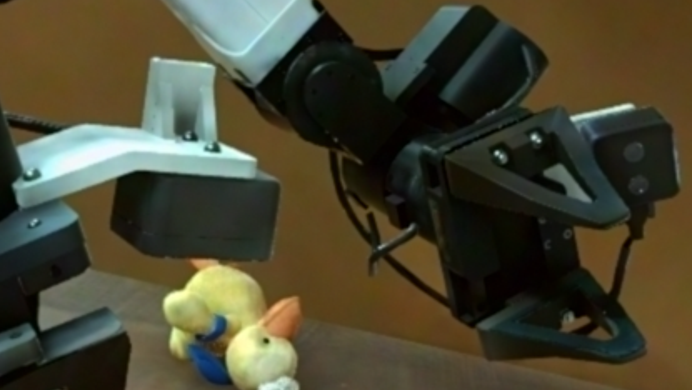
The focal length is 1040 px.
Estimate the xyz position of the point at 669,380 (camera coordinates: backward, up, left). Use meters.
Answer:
(-0.934, -0.155, -0.270)

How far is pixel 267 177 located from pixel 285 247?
62.5 centimetres

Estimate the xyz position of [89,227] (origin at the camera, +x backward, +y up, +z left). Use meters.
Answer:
(-0.947, -0.030, 0.237)

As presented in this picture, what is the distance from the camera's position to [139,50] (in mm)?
839

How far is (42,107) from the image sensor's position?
2.861 feet

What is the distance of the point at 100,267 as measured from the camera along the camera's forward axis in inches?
38.27

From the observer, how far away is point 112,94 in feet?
2.826

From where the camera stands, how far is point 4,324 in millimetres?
252

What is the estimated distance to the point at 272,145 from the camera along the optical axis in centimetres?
88.3

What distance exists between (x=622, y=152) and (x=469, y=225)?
8.9 cm

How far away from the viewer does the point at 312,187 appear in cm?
90.0

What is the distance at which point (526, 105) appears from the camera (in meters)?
0.872

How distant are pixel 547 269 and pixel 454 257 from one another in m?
0.053

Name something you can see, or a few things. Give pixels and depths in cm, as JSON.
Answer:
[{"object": "yellow plush animal toy", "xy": [257, 349], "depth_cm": 71.5}]
